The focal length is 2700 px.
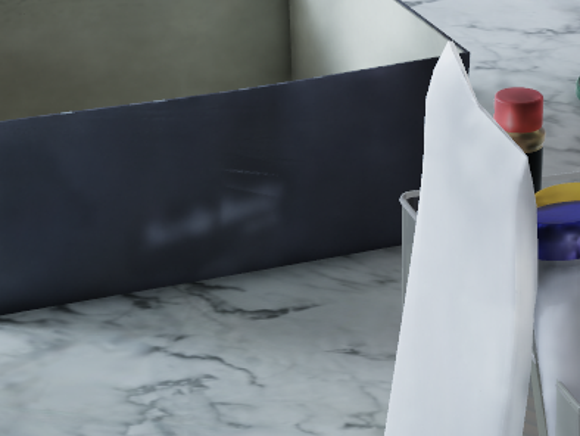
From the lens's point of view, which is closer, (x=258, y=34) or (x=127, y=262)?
(x=127, y=262)

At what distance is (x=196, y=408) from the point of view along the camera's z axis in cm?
141.3

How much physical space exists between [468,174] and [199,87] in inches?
25.83

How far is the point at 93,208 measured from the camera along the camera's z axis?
1511 mm

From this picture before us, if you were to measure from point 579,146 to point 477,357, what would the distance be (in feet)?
1.86

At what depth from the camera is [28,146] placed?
4.863ft

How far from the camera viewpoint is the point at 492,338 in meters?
1.18

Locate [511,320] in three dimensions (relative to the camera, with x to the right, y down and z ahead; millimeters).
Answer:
(96, 44, 1168)

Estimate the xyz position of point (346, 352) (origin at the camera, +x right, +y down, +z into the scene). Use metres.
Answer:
(0.031, 0.073, 1.473)

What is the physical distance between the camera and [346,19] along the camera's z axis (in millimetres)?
1718

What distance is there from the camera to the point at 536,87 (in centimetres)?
184.3

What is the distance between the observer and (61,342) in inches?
58.46

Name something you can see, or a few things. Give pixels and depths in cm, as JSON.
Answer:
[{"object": "white package", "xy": [482, 404], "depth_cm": 119.7}]

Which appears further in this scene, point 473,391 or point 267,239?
point 267,239

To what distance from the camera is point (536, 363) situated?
117.9 centimetres

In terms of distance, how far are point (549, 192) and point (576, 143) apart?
50.0cm

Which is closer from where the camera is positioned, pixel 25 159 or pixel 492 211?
pixel 492 211

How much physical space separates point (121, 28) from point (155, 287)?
0.28 m
